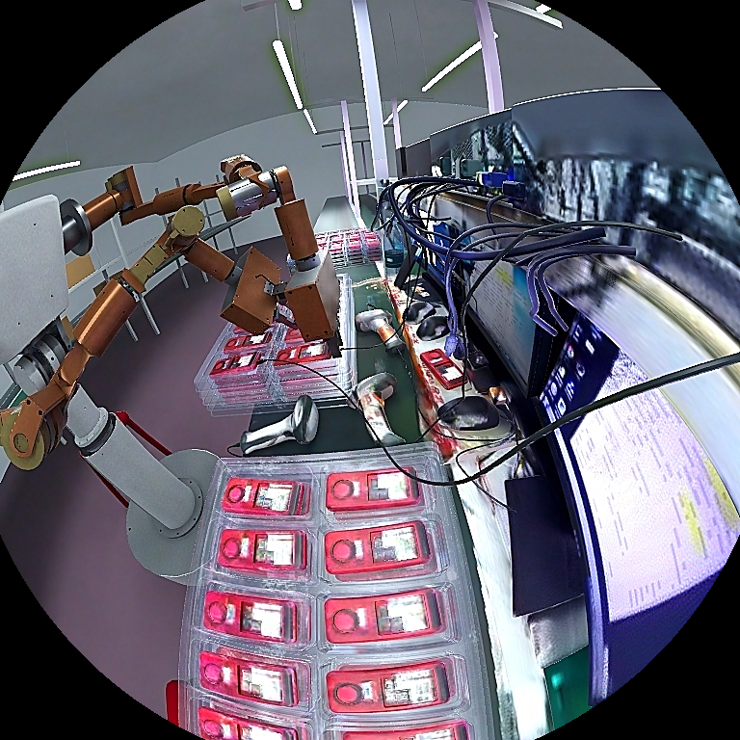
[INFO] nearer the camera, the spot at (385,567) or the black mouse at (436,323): the spot at (385,567)
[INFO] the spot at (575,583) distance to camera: 201 millimeters
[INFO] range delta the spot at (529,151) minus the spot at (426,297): -607 millimeters
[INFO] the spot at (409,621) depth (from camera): 189 millimeters
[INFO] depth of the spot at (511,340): 402 millimeters
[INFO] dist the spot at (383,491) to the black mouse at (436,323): 412 millimeters
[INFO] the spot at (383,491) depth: 309 millimeters
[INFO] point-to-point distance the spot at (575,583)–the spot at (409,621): 213 millimeters
